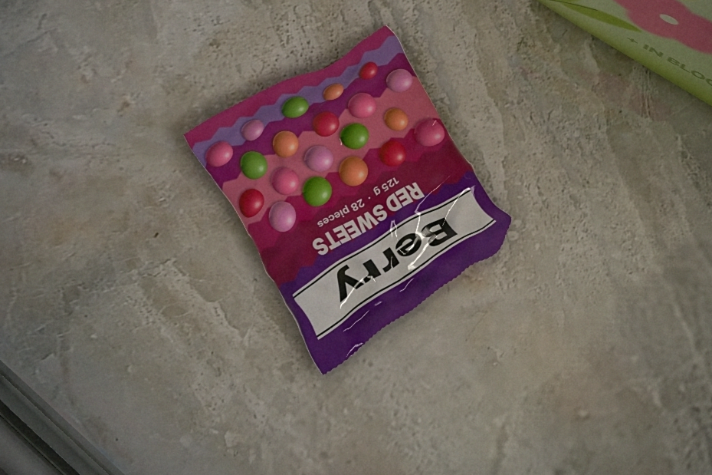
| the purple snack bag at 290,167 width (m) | 0.13 |
